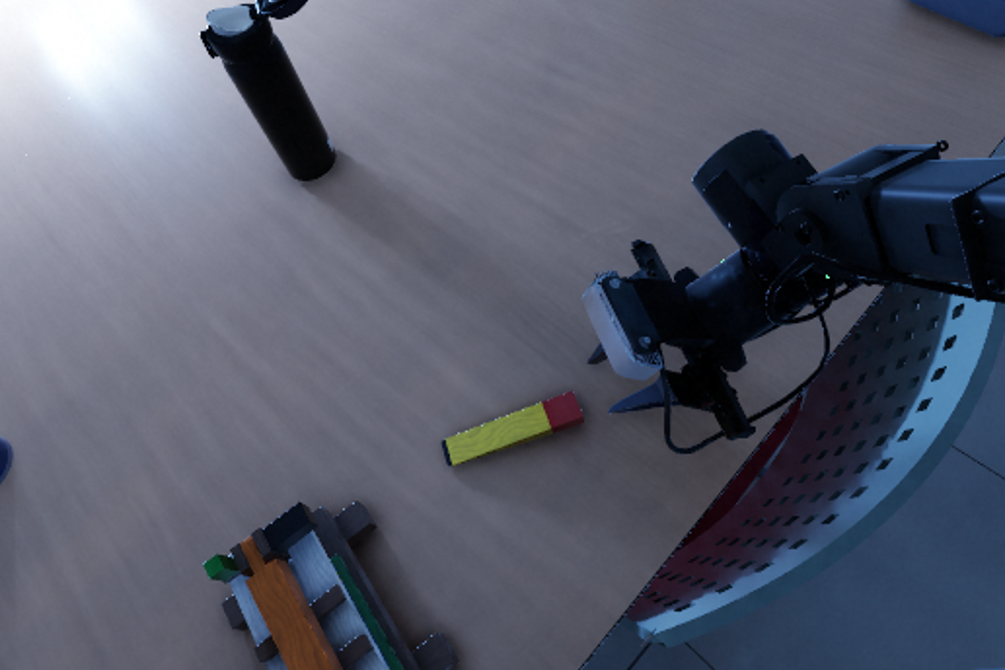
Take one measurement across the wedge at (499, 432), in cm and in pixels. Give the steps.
Actual size ≈ 12.8 cm
Endpoints: (444, 451), (578, 406)
Size in the image = √((578 - 444)² + (451 - 406)²) = 141 px
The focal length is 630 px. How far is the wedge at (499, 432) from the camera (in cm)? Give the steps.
Depth = focal length × actual size / size in the image = 630 × 12.8 / 141 = 57.2 cm
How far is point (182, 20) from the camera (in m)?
1.026
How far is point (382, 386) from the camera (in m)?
0.629
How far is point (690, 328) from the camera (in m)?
0.437
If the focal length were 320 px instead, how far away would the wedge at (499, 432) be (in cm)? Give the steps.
Depth = focal length × actual size / size in the image = 320 × 12.8 / 141 = 29.0 cm
